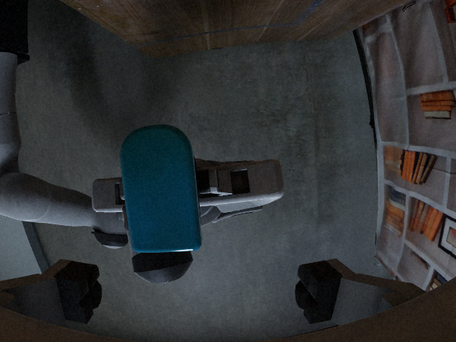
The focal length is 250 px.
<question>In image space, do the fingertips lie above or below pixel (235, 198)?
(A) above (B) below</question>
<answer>(B)</answer>
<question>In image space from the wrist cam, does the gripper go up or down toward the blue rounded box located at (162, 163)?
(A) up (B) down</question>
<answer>(A)</answer>
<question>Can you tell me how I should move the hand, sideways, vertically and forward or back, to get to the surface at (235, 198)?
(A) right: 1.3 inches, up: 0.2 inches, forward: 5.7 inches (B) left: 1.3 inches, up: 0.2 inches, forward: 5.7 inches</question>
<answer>(A)</answer>
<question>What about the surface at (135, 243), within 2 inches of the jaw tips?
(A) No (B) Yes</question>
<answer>(A)</answer>
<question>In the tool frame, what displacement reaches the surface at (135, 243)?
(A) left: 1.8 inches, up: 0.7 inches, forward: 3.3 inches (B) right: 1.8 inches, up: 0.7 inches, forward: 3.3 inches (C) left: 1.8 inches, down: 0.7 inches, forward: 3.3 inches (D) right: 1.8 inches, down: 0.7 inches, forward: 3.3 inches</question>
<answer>(C)</answer>
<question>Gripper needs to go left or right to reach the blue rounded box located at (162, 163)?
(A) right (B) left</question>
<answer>(B)</answer>
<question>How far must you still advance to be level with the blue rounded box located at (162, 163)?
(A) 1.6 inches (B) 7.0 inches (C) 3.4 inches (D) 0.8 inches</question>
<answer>(C)</answer>
